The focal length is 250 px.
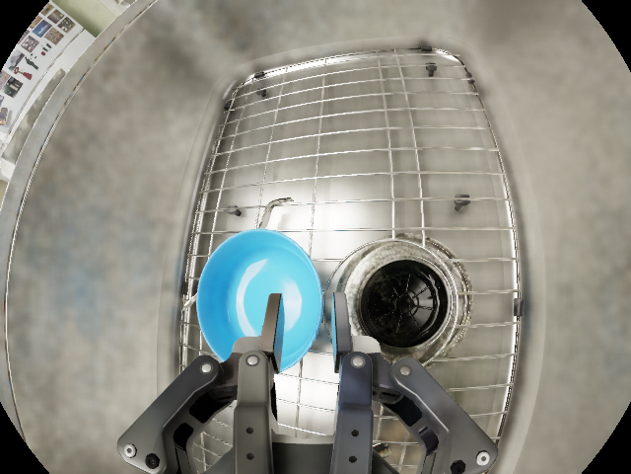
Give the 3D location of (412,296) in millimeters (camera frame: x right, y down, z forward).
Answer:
(94, 58, 220)

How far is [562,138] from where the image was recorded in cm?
10.3

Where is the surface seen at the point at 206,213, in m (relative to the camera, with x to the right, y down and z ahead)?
(-0.141, -0.030, 0.294)

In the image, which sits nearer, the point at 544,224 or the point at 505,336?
the point at 544,224

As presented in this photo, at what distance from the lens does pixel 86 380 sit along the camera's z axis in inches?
5.31

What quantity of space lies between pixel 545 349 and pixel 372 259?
184mm

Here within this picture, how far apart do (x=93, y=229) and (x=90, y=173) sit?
0.182ft

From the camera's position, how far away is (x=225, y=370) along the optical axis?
8.5 cm

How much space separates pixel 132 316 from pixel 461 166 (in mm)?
386

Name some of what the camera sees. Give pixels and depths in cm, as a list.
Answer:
- utensil (271, 203): 23.1 cm
- sink grid rack (464, 197): 18.6 cm

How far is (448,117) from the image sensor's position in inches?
9.15

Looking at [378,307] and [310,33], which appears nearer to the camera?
[378,307]

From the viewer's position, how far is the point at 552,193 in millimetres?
127

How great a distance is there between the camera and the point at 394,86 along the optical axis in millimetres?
266

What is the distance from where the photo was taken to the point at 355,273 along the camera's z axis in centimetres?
23.0

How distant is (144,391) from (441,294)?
34.3cm

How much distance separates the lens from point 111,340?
0.176 m

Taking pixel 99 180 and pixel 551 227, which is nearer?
pixel 551 227
